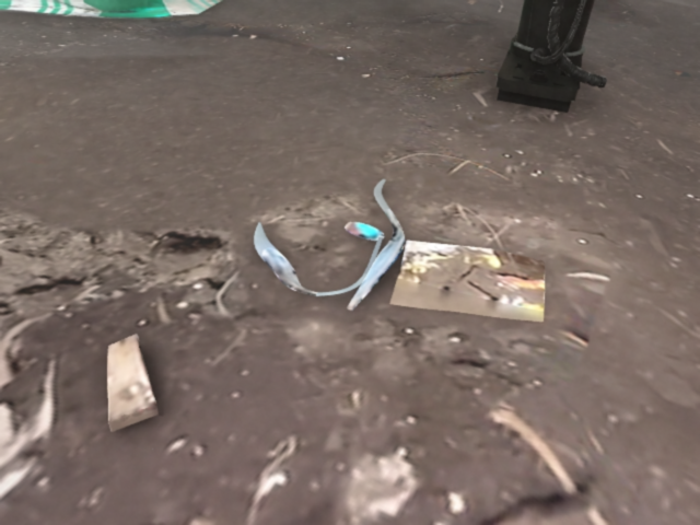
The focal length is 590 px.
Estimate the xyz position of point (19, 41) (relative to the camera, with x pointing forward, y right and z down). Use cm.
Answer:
(58.2, -32.4, -21.7)

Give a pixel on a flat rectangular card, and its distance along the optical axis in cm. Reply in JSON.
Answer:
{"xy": [444, 283], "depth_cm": 31.2}

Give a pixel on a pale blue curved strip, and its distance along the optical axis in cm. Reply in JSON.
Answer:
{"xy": [386, 260], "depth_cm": 32.4}

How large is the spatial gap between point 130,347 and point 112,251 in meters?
0.09

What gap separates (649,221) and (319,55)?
0.36m

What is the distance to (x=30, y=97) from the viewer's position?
1.589 ft

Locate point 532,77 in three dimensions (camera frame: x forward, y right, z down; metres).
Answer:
(0.516, 0.158, -0.161)

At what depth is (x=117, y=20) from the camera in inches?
26.84

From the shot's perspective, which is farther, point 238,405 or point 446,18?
point 446,18

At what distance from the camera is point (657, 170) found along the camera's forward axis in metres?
0.45

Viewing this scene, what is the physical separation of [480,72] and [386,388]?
1.412 ft

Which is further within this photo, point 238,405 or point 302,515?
point 238,405

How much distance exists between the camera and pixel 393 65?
0.59m

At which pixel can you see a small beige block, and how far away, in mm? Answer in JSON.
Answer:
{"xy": [125, 393], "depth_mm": 238}

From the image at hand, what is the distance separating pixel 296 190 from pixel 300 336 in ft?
0.44

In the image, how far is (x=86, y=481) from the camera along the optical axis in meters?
0.21

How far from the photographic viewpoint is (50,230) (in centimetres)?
34.2

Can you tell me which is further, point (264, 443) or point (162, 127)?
point (162, 127)

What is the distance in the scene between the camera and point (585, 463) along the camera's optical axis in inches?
8.70

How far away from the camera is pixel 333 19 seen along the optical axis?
0.70 metres
